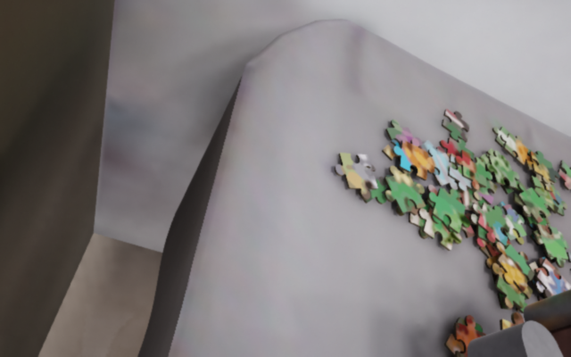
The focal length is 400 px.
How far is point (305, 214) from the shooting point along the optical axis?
0.24 meters

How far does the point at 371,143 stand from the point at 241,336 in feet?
0.56

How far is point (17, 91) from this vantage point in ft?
0.81

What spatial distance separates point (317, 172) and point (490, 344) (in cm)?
13.5

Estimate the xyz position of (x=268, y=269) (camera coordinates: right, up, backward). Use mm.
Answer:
(-9, -49, -216)

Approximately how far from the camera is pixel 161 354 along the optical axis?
208 millimetres

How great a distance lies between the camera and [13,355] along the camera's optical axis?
0.53 m

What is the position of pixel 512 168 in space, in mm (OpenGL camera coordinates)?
(206, 9, -363)

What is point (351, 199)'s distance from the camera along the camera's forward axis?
10.42 inches

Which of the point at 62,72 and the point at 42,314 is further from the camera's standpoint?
the point at 42,314

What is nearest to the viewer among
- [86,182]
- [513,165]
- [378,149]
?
[378,149]

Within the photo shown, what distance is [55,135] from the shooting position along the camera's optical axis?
35.7cm

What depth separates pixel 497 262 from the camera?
0.29m

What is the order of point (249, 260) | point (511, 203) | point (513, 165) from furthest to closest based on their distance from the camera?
point (513, 165) > point (511, 203) > point (249, 260)

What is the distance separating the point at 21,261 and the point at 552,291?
471 mm

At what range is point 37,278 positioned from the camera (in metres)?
0.50

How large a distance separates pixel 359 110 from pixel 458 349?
0.18m

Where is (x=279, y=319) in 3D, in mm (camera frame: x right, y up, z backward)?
(-3, -73, -205)

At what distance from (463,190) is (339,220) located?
0.12 m

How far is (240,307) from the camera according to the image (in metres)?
0.20

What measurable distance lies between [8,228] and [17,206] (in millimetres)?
18

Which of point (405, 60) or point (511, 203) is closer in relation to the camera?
point (511, 203)

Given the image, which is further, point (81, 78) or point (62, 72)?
point (81, 78)
